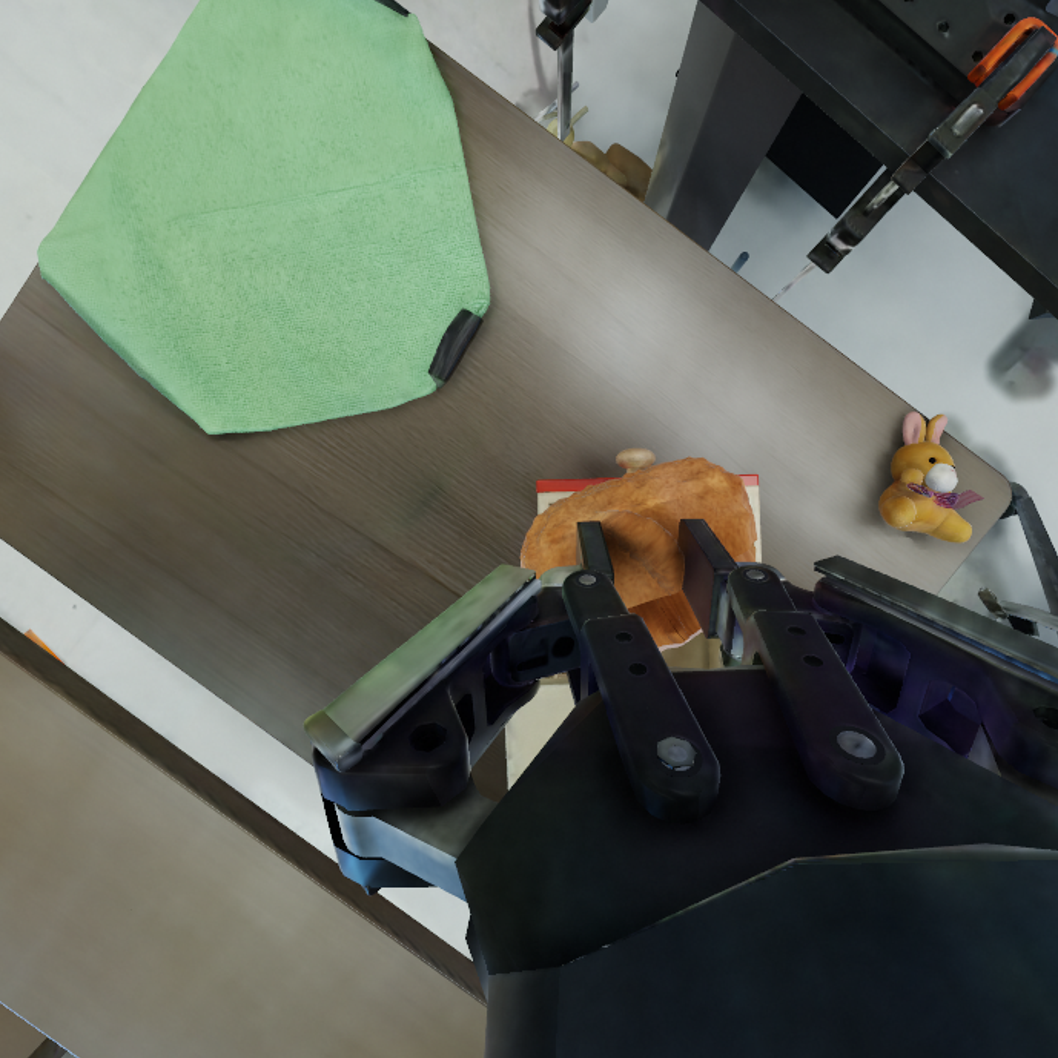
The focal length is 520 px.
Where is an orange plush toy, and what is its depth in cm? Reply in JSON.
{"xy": [923, 512], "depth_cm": 32.4}
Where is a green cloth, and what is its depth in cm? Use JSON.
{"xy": [340, 163], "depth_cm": 34.7}
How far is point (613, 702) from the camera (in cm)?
8.3
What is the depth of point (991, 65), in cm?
28.4
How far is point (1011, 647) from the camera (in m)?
0.094
